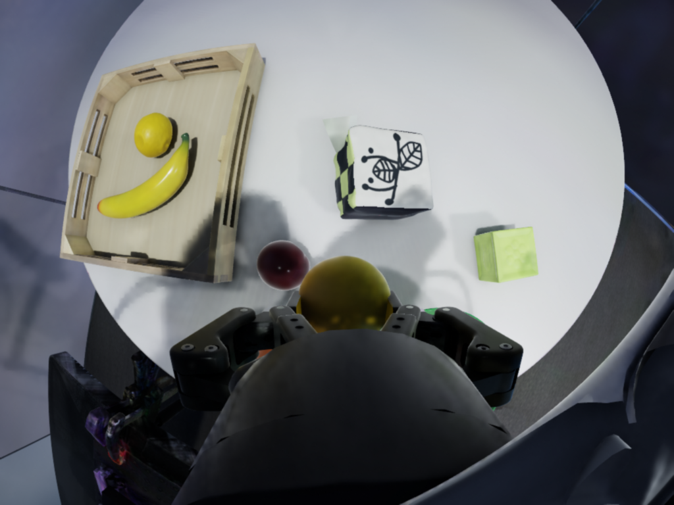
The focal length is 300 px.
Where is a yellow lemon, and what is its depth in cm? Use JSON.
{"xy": [153, 125], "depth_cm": 30.8}
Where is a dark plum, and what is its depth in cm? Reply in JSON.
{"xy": [290, 260], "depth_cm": 29.6}
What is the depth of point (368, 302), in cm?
17.0
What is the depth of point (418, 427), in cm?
3.4
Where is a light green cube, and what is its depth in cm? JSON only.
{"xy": [517, 258], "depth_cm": 28.1}
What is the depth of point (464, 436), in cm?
3.3
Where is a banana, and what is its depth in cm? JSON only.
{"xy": [176, 174], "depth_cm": 32.1}
